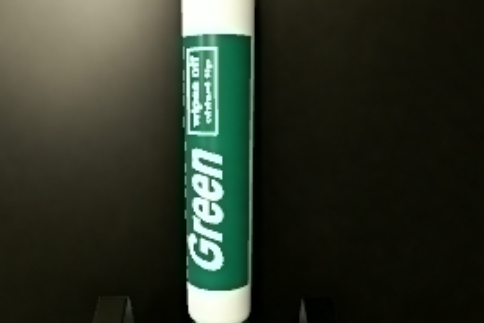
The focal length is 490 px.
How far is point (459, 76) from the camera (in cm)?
13.6
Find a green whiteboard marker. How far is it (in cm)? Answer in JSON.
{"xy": [210, 189], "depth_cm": 12.2}
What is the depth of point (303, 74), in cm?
13.6
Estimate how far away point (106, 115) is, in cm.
13.8
